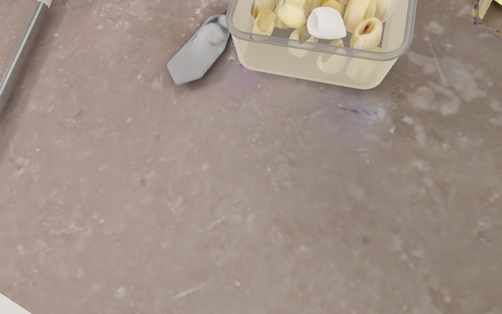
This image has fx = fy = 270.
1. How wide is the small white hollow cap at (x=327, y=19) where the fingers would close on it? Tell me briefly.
Best guess: 1 centimeter.
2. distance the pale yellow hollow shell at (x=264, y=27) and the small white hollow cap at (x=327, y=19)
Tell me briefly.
Close to 2 centimeters.
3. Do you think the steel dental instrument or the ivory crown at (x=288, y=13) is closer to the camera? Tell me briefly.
Should be the ivory crown.
